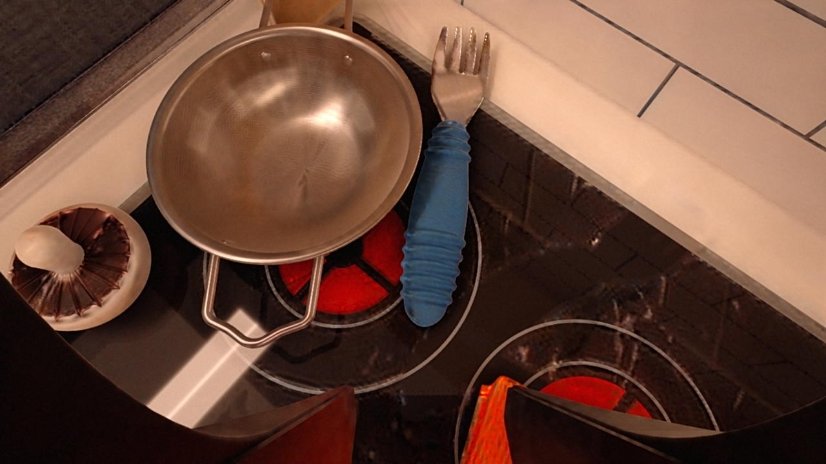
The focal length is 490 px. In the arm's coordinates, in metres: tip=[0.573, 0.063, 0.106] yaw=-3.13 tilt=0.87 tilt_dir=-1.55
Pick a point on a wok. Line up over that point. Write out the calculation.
Wok: at (233, 123)
Spot straight below the gripper: (426, 402)
Error right in the image: about -0.079 m
Error up in the image: about 0.110 m
Image right, in the arm's axes = (cos(yaw), sin(yaw)) = (cos(-3.13), sin(-3.13)) = (-1.000, -0.012)
Image up, in the arm's axes = (-sin(yaw), cos(yaw)) = (0.012, -1.000)
Move = error right * image right + error up * image up = -0.079 * (-1.000, -0.012) + 0.110 * (0.012, -1.000) = (0.080, -0.109) m
New position = tip + move = (0.573, 0.063) + (0.080, -0.109) = (0.653, -0.046) m
Length of the move = sqrt(0.080^2 + (-0.109)^2) = 0.135 m
Lined up to begin with (within 0.02 m)? 0.135 >= 0.02, so no
